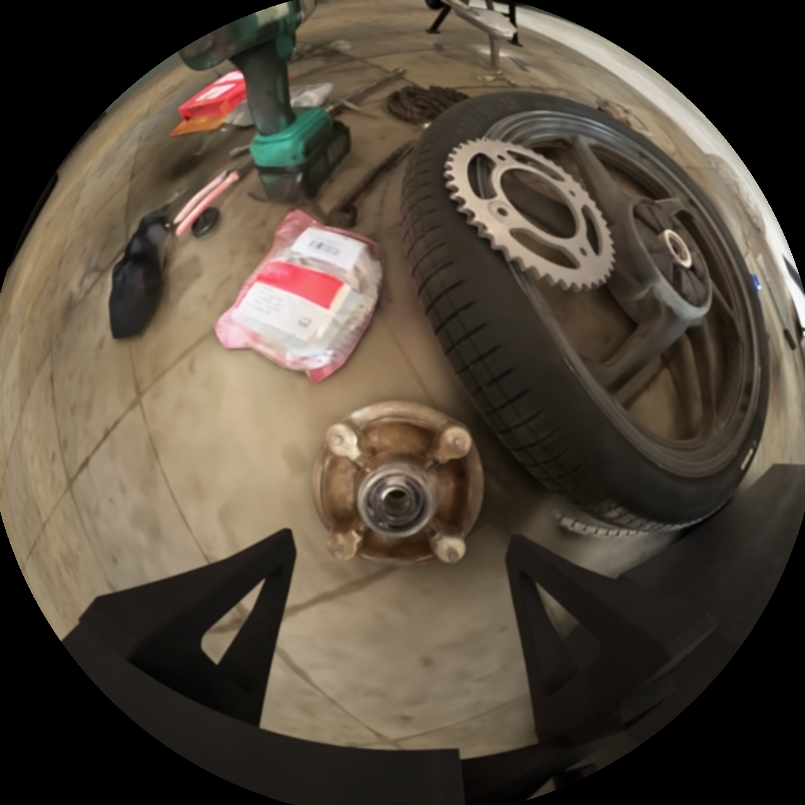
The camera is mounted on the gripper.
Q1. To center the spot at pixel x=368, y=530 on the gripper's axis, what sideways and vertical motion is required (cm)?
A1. To line the gripper up with the spot at pixel x=368, y=530 in its own frame, it should move 2.5cm left and 6.9cm down.

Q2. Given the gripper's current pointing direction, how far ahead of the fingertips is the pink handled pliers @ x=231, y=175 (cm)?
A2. 23.5cm in the pointing direction.

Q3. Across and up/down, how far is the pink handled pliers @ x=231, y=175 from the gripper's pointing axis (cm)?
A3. It's 22.1cm left and 29.5cm up in the gripper's frame.

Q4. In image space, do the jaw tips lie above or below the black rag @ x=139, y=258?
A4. The jaw tips appear below the black rag @ x=139, y=258 in the photo.

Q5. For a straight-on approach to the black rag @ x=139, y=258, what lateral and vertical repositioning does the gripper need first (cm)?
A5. Slide 32.3cm left and 18.9cm up.

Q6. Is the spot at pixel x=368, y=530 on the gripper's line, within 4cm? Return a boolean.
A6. False

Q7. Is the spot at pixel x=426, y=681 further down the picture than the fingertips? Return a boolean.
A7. True.

